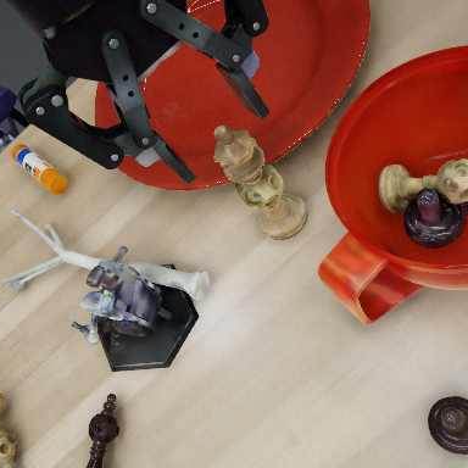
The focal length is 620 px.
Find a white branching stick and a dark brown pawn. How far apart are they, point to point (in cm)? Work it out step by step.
White branching stick: at (77, 261), depth ≈ 51.2 cm
Dark brown pawn: at (456, 412), depth ≈ 31.9 cm
Gap in the image plane ≈ 23.8 cm
Depth gap = 51.2 − 31.9 = 19.3 cm
Total distance = √(gap in the image plane² + depth gap²) = √(23.8² + 19.3²) = 30.6 cm
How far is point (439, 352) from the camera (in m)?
0.37
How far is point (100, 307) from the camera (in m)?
0.42
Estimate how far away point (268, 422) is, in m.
0.40
